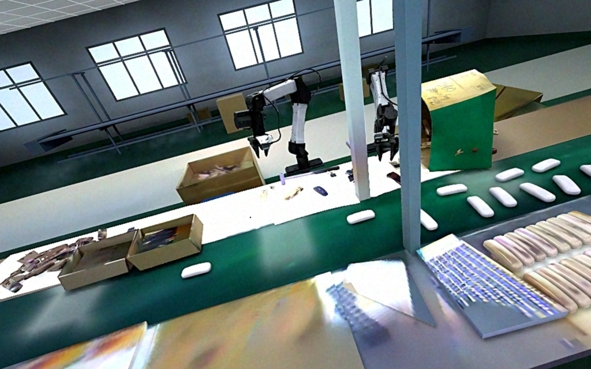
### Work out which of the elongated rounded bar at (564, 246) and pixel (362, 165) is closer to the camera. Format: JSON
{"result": "elongated rounded bar at (564, 246)"}

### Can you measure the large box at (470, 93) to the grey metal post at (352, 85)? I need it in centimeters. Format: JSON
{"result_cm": 49.5}

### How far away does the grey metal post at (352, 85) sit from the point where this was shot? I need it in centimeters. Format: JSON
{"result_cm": 75.0}

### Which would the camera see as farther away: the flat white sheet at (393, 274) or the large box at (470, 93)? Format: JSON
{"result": "large box"}

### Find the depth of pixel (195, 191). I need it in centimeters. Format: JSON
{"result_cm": 230.8}

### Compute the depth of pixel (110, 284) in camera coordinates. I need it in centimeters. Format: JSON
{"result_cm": 88.8}

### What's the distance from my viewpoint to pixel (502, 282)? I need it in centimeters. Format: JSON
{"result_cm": 56.7}

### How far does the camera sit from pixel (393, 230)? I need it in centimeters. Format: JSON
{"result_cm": 80.8}

